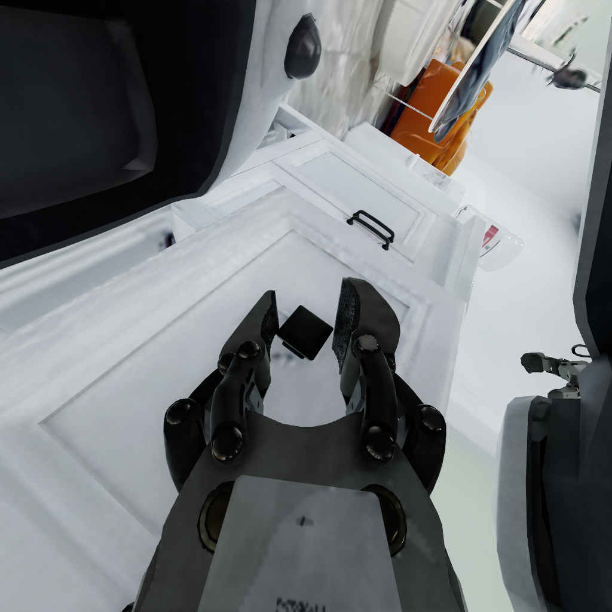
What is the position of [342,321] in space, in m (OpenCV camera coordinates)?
(0.019, 0.008, 0.114)

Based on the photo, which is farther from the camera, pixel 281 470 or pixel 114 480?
pixel 114 480

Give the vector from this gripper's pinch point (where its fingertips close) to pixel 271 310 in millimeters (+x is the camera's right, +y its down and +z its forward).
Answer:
(-19, 10, -23)

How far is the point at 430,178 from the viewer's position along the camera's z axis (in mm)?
1469

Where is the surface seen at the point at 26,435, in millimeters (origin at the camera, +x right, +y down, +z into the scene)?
(-118, 55, 90)

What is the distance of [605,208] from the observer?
0.107 metres

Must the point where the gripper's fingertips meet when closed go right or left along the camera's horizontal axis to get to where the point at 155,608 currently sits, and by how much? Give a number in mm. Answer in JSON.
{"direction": "left", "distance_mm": 32}

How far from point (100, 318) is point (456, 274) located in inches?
24.06

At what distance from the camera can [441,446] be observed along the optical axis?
0.070 meters

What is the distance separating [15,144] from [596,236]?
45.3 cm

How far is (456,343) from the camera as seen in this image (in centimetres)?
17.3

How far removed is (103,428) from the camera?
9.9 cm

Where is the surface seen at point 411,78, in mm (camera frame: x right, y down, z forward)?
(566, -1221, 1141)

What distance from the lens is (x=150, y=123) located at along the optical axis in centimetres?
26.8

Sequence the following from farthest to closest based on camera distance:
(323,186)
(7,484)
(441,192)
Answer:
(441,192), (323,186), (7,484)

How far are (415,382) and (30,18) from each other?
0.411 meters

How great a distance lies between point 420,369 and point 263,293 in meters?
0.127

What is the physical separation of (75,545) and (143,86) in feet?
1.271

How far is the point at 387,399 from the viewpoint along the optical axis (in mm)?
66

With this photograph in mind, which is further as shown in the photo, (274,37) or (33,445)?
(274,37)

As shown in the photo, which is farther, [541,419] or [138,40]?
[138,40]

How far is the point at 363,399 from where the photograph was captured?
72 millimetres

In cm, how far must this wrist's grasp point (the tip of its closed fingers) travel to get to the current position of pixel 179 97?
28.0

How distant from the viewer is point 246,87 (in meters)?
0.215

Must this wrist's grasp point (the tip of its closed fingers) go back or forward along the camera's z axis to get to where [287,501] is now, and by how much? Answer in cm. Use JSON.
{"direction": "back", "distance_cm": 7.9}

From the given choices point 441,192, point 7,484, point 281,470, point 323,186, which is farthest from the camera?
point 441,192

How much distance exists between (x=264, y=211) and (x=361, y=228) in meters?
0.387
